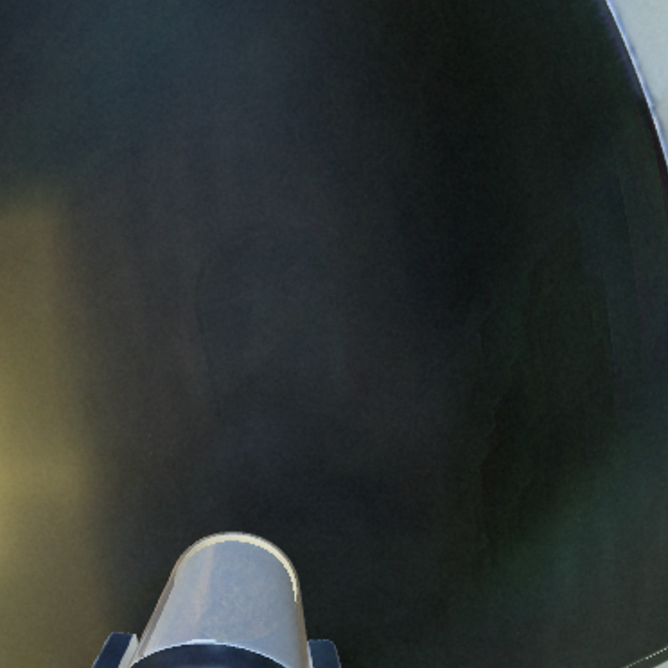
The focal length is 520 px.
From where the camera is, is the spice jar @ (266, 618) the more distant one compared to point (386, 223)? (yes/no)
no
Let me know the depth of point (580, 40). Measure in centimeters. Just the number.
24.3
How far does the camera sit from point (8, 516) (centimeters)? Just the number.
20.4
I want to know how far point (413, 480) is from the camera. Measure in centimeters. Just the number.
22.4
What's the camera depth reading for point (584, 302) (centimeters)? Just the number.
23.5
